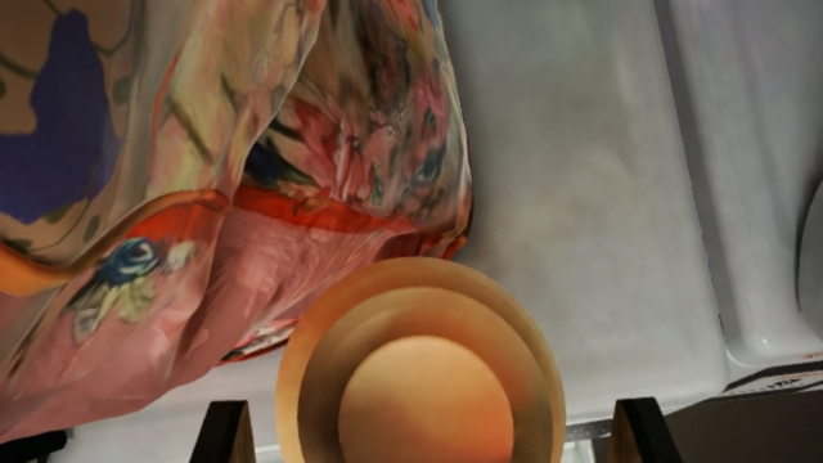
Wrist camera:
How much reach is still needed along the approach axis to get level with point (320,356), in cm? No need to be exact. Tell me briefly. Point (320,356): 2cm.
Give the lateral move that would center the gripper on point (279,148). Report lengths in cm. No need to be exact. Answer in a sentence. I'd say 5cm left.
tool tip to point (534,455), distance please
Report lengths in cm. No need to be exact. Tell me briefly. Approximately 3cm.
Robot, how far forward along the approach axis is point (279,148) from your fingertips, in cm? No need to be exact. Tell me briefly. 13cm or so.
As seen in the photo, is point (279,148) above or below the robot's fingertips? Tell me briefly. Point (279,148) appears above the robot's fingertips in the photo.
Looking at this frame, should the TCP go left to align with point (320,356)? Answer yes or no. yes
